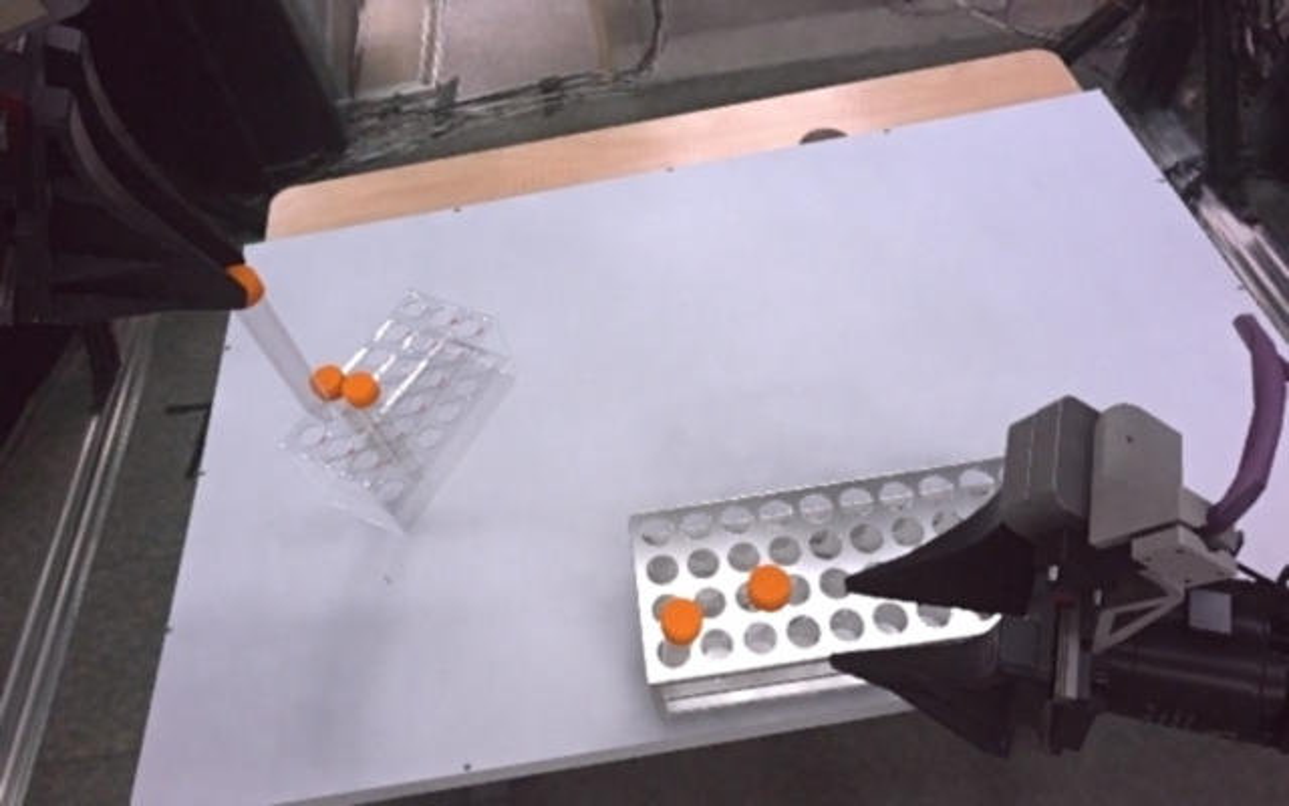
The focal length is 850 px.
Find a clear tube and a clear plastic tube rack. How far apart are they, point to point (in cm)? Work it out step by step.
Clear tube: pixel (262, 329), depth: about 42.3 cm
Clear plastic tube rack: pixel (446, 397), depth: about 62.3 cm
Difference in the image plane: about 5.6 cm
Depth difference = 62.3 - 42.3 = 20.0 cm
Straight-line distance = sqrt(difference in the image plane^2 + depth difference^2) = sqrt(5.6^2 + 20.0^2) = 20.8 cm
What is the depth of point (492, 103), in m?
2.04
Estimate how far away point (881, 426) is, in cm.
60.6
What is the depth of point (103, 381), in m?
1.54
